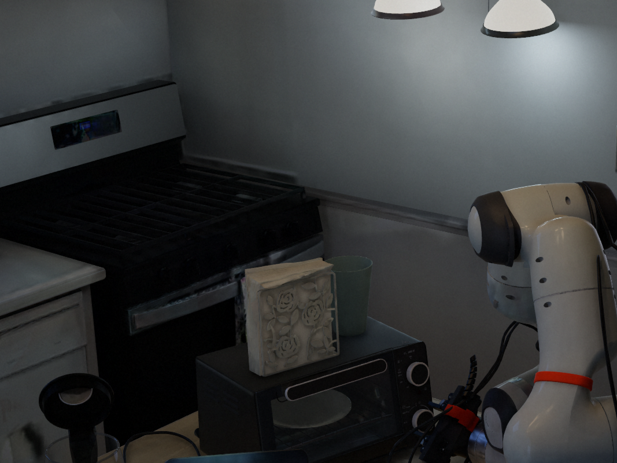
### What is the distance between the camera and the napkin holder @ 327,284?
8.1 feet

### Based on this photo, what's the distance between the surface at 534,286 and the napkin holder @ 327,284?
2.0 feet

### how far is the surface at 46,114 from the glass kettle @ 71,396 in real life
6.8 feet

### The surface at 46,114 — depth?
13.6 feet

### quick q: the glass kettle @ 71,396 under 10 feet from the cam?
yes

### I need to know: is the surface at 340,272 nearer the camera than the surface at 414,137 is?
yes

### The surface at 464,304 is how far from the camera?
13.2 feet

